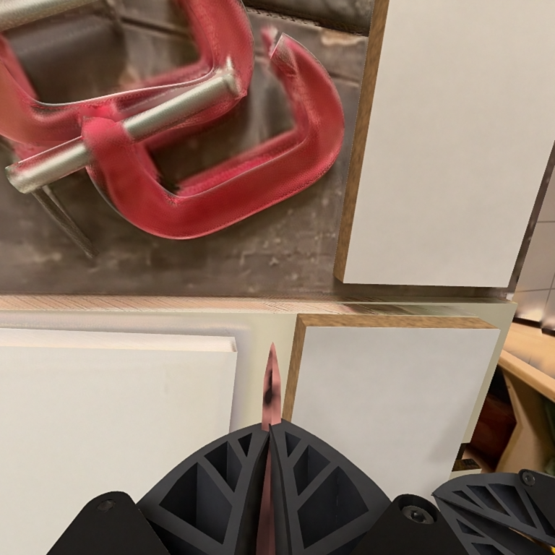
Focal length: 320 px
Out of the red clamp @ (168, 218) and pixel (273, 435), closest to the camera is pixel (273, 435).
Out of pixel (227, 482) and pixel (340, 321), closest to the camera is pixel (227, 482).
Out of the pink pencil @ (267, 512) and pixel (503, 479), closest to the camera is the pink pencil @ (267, 512).
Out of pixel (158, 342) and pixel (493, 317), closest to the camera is pixel (158, 342).
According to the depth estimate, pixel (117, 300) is 0.163 meters from the camera.
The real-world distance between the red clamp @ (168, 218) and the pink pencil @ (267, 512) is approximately 0.123 meters.
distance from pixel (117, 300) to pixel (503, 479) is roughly 0.207 meters
